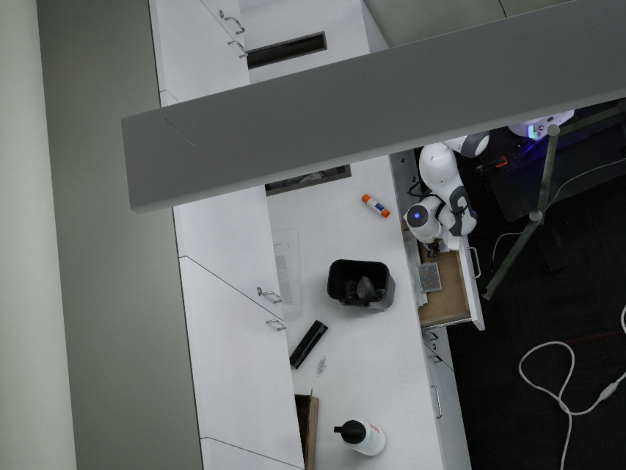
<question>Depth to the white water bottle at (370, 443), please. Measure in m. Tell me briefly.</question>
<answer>3.84 meters from the camera.</answer>
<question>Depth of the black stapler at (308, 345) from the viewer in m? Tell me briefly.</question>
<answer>Estimated at 4.11 meters.</answer>
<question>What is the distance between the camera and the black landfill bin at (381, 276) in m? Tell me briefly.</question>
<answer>I'd estimate 4.13 meters.</answer>
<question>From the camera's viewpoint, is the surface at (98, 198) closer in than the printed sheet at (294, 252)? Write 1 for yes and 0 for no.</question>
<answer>1</answer>
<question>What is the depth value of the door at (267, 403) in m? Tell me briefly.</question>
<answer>The door at (267, 403) sits about 3.37 meters away.</answer>
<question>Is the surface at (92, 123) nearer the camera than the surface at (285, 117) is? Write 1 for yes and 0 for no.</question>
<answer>0</answer>
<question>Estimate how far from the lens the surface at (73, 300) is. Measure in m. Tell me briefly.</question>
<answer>Estimated at 3.06 meters.</answer>
